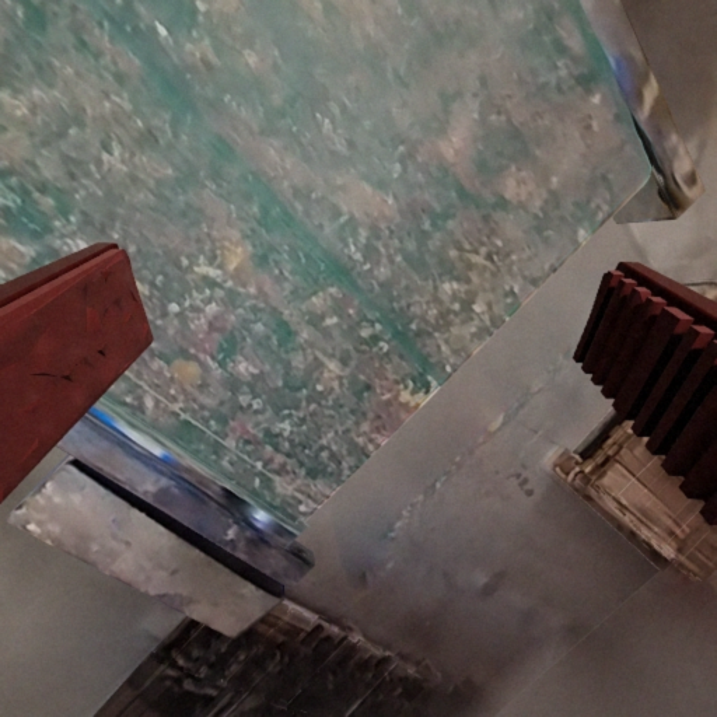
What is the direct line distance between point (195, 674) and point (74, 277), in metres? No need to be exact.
1.83 m.
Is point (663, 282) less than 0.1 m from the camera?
Yes.
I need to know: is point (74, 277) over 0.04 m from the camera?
Yes.
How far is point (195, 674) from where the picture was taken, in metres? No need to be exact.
1.37 m.
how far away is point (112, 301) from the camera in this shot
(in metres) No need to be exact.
0.07 m.
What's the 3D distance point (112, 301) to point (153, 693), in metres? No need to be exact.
1.87 m.
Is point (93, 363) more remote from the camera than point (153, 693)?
No.
